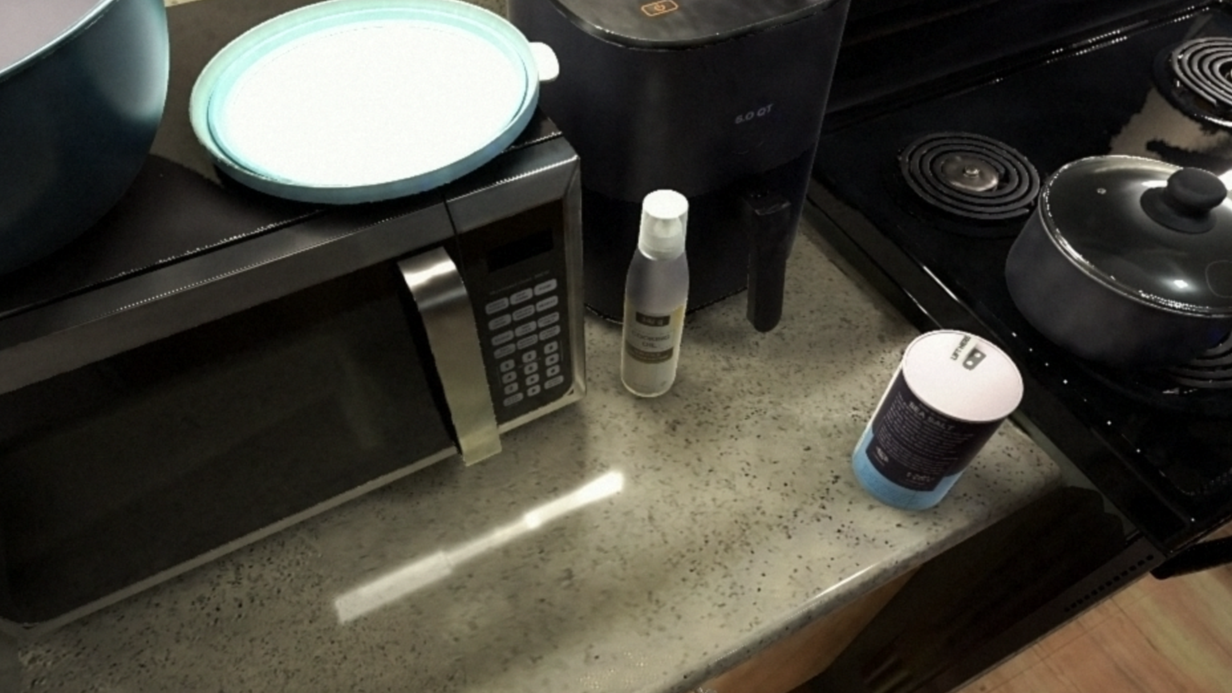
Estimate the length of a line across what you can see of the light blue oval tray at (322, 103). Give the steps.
Physical size ≈ 23.3 cm
Opposite edges: (189, 120), (557, 74)
Size in pixels = √((557 − 189)² + (120 − 74)²) = 371 px
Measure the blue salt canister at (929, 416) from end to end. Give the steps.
Physical size ≈ 15.7 cm
Opposite edges: (868, 492), (990, 342)
Size in pixels = √((990 − 868)² + (492 − 342)²) = 193 px
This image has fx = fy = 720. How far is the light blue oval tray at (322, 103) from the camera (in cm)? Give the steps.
Depth = focal length × physical size ÷ size in pixels = 720 × 23.3 ÷ 371 = 45.2 cm
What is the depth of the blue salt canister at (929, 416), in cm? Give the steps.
Depth = focal length × physical size ÷ size in pixels = 720 × 15.7 ÷ 193 = 58.6 cm
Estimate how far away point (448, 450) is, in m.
0.607
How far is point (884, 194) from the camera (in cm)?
78.3
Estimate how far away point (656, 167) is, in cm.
58.5
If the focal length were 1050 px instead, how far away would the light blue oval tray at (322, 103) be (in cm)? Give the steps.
Depth = focal length × physical size ÷ size in pixels = 1050 × 23.3 ÷ 371 = 65.9 cm
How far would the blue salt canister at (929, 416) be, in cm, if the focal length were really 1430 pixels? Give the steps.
Depth = focal length × physical size ÷ size in pixels = 1430 × 15.7 ÷ 193 = 116.3 cm
